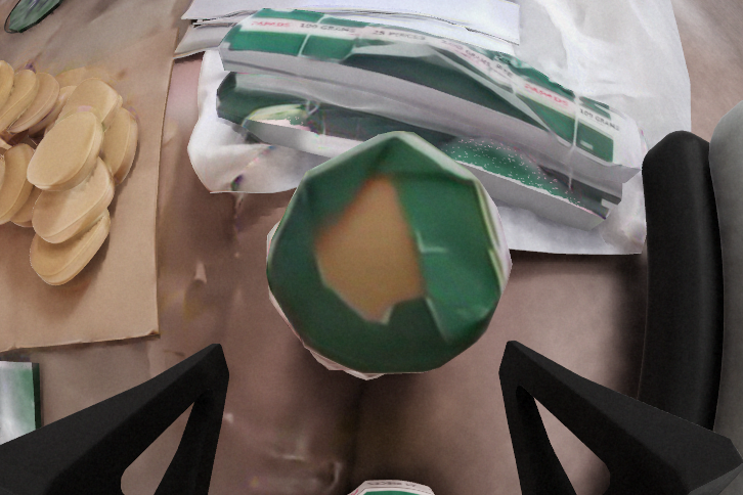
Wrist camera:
I need to center on the round green packet near (431, 287). Shift left or right?
right
would 7.4cm of forward travel leave the gripper short of the round green packet near (431, 287)
(yes/no)
no
For point (291, 132), what's the left/right correction for the gripper (cm)?
left 5.5cm
Which of these is nearer to the robot's fingertips: point (518, 196) or point (106, 113)?
point (518, 196)
If we only count the gripper's forward direction, how far is point (291, 132) from the fingertips (cm)?
approx. 21.0cm
